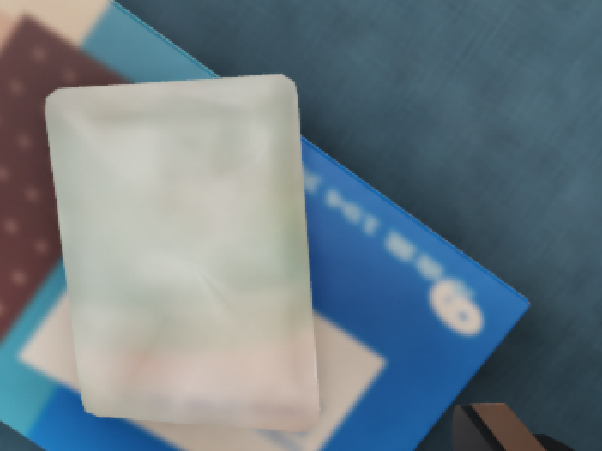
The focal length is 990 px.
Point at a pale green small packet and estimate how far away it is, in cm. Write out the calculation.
Location: (192, 258)
Edge pixels: (169, 82), (194, 423)
Apparent size = √((194 − 169)² + (423 − 82)²) = 342 px
Real size ≈ 7.9 cm
Distance from the camera = focal length × real size ÷ apparent size = 990 × 7.9 ÷ 342 = 22.9 cm
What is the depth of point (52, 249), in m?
0.227
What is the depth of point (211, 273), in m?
0.224
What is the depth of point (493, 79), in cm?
27.3
